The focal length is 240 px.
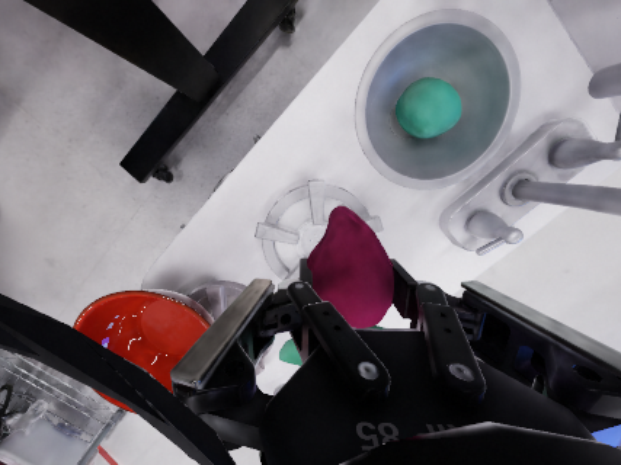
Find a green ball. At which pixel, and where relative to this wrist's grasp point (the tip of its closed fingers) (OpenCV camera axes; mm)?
(426, 95), offset (92, -165, 81)

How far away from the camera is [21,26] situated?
0.554 m

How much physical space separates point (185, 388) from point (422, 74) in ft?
1.186

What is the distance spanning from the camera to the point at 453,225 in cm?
27.3

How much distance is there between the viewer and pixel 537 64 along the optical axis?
0.819 ft

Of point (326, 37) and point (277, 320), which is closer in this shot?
point (277, 320)

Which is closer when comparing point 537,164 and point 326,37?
point 537,164

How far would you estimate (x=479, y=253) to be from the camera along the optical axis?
0.237 metres

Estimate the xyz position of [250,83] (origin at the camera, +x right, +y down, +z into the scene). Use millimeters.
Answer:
(-158, -388, 617)

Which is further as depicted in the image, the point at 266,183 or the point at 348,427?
the point at 266,183

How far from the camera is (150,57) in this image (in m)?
0.342

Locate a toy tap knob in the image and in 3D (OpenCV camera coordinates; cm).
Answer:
(483,221), at (17.1, -1.1, 25.3)

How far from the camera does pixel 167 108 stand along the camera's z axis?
552 mm

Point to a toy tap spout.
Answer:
[608,196]

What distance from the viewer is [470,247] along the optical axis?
28.1 cm

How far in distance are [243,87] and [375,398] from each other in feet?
2.373

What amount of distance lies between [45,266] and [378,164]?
107.2cm

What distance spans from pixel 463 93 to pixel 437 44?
0.212 feet

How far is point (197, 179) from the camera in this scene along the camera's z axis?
2.227ft

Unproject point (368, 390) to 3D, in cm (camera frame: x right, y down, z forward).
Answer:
(1.5, 4.1, 6.4)
